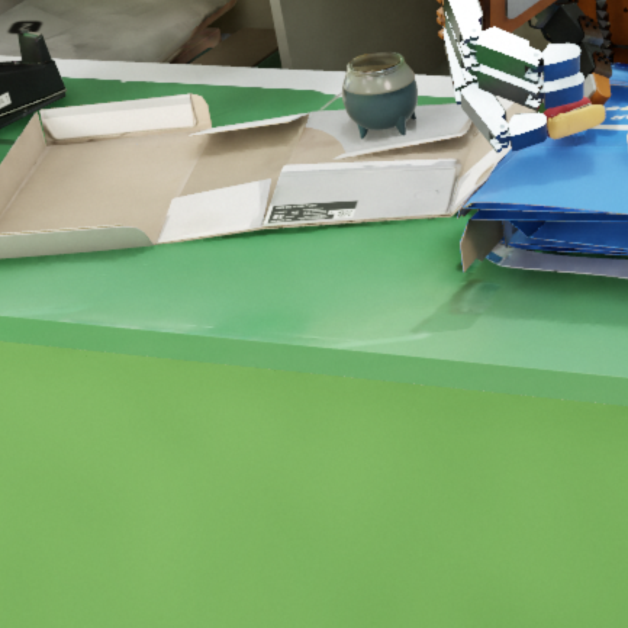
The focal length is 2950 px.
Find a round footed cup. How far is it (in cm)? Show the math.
Pixel: (390, 80)
Edges: (342, 95), (417, 95)
Span in pixels = 417 - 342 = 75 px
True span ≈ 8.1 cm
Distance = focal length * true span / span in pixels = 2950 * 8.1 / 75 = 318.6 cm
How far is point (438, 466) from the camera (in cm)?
275.9
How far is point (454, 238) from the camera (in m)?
2.940
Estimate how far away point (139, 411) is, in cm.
290.4
